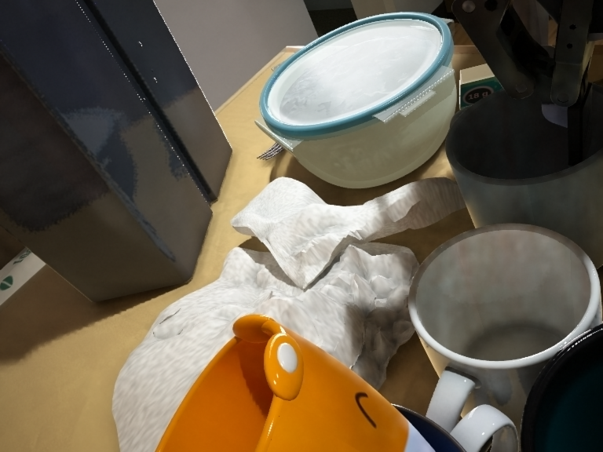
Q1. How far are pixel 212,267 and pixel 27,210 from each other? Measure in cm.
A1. 14.9 centimetres.

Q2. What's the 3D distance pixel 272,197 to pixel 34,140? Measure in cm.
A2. 17.1 centimetres.

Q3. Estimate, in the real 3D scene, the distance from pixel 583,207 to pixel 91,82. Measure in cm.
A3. 32.3 centimetres.

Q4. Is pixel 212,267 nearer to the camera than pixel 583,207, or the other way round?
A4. Pixel 583,207.

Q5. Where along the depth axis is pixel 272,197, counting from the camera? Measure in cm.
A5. 41.7 centimetres.

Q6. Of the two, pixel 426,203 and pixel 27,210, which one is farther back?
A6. Pixel 27,210.

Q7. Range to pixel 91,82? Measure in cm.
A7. 37.6 centimetres.

